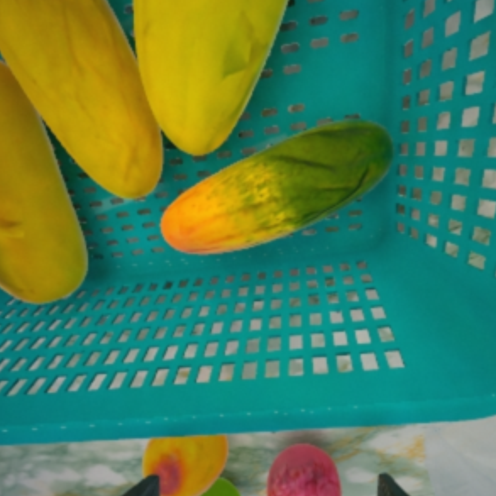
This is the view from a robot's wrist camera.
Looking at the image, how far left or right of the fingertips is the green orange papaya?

right by 0.1 centimetres

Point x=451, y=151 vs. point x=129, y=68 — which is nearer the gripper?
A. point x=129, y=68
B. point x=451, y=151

B. point x=451, y=151

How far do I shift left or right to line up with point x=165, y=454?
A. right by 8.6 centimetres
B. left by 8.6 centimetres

B. left by 8.6 centimetres

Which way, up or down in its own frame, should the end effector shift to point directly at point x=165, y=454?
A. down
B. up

A. down

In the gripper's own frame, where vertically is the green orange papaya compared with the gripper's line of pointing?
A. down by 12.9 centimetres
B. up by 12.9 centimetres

B. up by 12.9 centimetres

